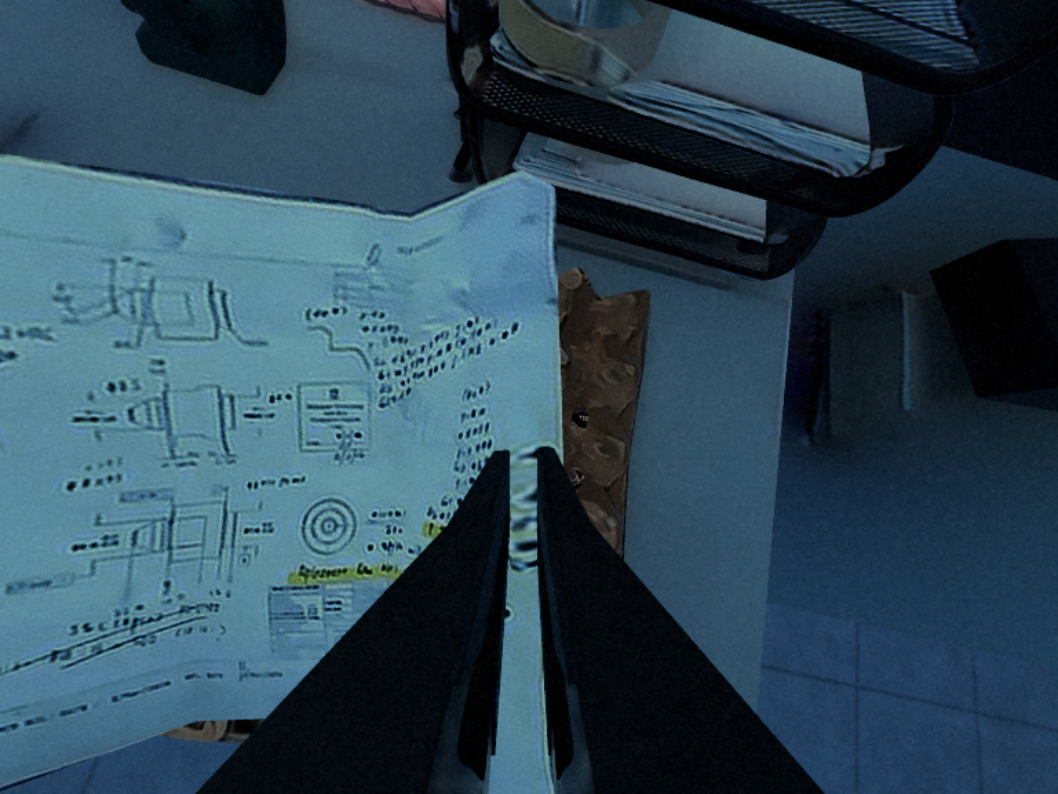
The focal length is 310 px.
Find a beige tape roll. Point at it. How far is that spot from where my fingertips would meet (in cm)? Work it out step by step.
Where the fingertips would meet: at (523, 463), depth ≈ 9.3 cm
Beige tape roll: at (557, 57), depth ≈ 15.9 cm
Forward = object depth − fingertip depth = 15.9 − 9.3 = 6.6 cm
Right of the fingertips ≈ 1.6 cm
Down from the fingertips ≈ -19.1 cm
Distance = √(forward² + right² + down²) = √(6.6² + 1.6² + (-19.1)²) = 20.3 cm
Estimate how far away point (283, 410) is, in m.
0.13
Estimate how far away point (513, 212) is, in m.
0.12
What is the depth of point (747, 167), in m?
0.18
